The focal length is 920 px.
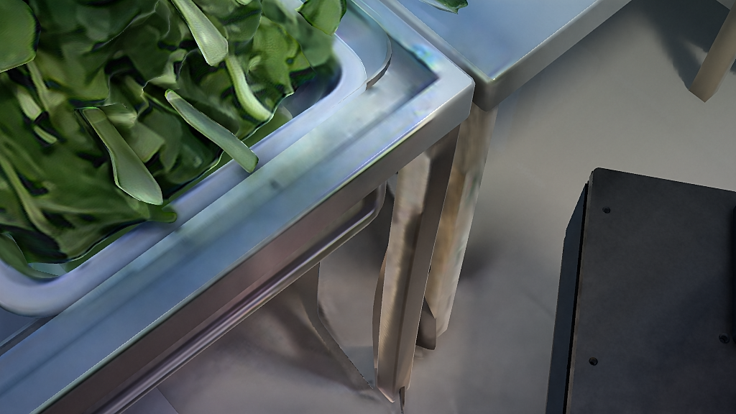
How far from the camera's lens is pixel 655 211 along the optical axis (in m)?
1.122

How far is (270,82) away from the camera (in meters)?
0.771

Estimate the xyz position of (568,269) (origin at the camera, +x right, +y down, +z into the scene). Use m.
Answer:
(0.258, 0.080, 1.192)

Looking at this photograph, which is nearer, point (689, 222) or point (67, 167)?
point (67, 167)

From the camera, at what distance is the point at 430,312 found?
4.534ft

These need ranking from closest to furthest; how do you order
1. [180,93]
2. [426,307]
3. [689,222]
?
[180,93]
[689,222]
[426,307]

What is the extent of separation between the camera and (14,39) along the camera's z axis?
603mm

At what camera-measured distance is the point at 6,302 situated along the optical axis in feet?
2.117

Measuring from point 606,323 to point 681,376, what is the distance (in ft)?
0.319

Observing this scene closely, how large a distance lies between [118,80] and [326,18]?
19.0 centimetres

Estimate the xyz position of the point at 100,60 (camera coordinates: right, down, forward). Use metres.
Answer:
(-0.184, -0.100, 0.634)

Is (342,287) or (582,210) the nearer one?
(582,210)

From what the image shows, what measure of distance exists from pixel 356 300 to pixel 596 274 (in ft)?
1.401

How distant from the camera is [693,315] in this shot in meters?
1.055

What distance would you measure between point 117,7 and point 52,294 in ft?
0.670

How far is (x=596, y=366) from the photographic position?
3.354 feet

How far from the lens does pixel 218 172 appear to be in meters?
0.701

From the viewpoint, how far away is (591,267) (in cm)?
108.4

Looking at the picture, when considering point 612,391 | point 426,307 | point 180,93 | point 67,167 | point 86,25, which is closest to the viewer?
point 86,25

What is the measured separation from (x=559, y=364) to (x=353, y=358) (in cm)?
39.0

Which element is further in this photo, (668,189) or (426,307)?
(426,307)

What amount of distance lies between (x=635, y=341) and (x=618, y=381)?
53mm

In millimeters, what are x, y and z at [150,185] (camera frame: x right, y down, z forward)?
(-154, -15, 656)
